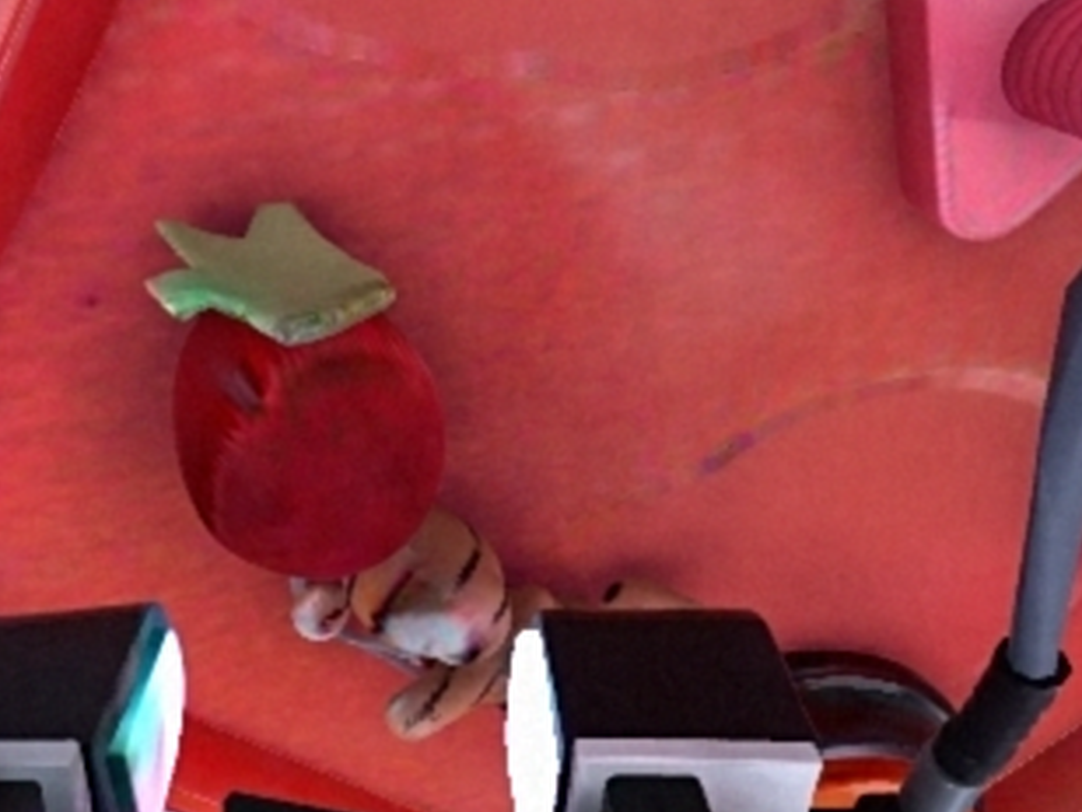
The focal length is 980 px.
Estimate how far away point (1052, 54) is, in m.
0.135
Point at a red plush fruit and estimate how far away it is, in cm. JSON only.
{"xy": [292, 477], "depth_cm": 14.2}
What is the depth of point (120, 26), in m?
0.150
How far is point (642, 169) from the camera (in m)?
0.165
